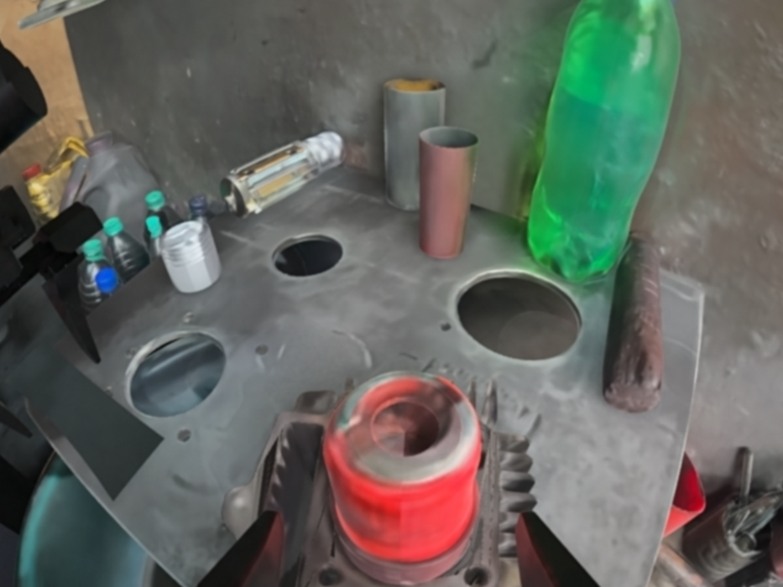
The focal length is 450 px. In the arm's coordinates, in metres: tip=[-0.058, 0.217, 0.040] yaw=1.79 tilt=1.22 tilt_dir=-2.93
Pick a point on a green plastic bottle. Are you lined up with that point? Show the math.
Green plastic bottle: pixel (629, 1)
Where the gripper would land if it went straight down: (399, 532)
Gap right in the picture: about 0.135 m
Gap up in the picture: about 0.236 m
Picture right, in the arm's axes = (cos(yaw), sin(yaw)) = (cos(1.79), sin(1.79)) = (-0.217, 0.976)
Picture up, in the arm's axes = (-sin(yaw), cos(yaw)) = (-0.976, -0.217)
Move = gap right * picture right + gap up * picture up = 0.135 * (-0.217, 0.976) + 0.236 * (-0.976, -0.217) = (-0.260, 0.081) m
Goal = tip + move = (-0.058, 0.217) + (-0.260, 0.081) = (-0.318, 0.298) m
Distance to move = sqrt((-0.260)^2 + 0.081^2) = 0.272 m
Lined up (within 0.02 m)? 0.272 >= 0.02, so no
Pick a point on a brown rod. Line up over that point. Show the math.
Brown rod: pixel (637, 383)
Where the gripper would land if it went straight down: (399, 532)
Gap right in the picture: about 0.143 m
Gap up in the picture: about 0.103 m
Picture right, in the arm's axes = (cos(yaw), sin(yaw)) = (cos(1.79), sin(1.79)) = (-0.217, 0.976)
Picture up, in the arm's axes = (-sin(yaw), cos(yaw)) = (-0.976, -0.217)
Move = gap right * picture right + gap up * picture up = 0.143 * (-0.217, 0.976) + 0.103 * (-0.976, -0.217) = (-0.132, 0.117) m
Goal = tip + move = (-0.058, 0.217) + (-0.132, 0.117) = (-0.190, 0.334) m
Distance to move = sqrt((-0.132)^2 + 0.117^2) = 0.176 m
Already lined up (within 0.02 m)? 0.176 >= 0.02, so no
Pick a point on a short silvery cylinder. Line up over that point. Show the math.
Short silvery cylinder: pixel (190, 259)
Where the gripper would land if it went straight down: (399, 532)
Gap right in the picture: about -0.163 m
Gap up in the picture: about 0.218 m
Picture right, in the arm's axes = (cos(yaw), sin(yaw)) = (cos(1.79), sin(1.79)) = (-0.217, 0.976)
Picture up, in the arm's axes = (-sin(yaw), cos(yaw)) = (-0.976, -0.217)
Move = gap right * picture right + gap up * picture up = -0.163 * (-0.217, 0.976) + 0.218 * (-0.976, -0.217) = (-0.177, -0.206) m
Goal = tip + move = (-0.058, 0.217) + (-0.177, -0.206) = (-0.235, 0.011) m
Distance to move = sqrt((-0.177)^2 + (-0.206)^2) = 0.272 m
Already lined up (within 0.02 m)? 0.272 >= 0.02, so no
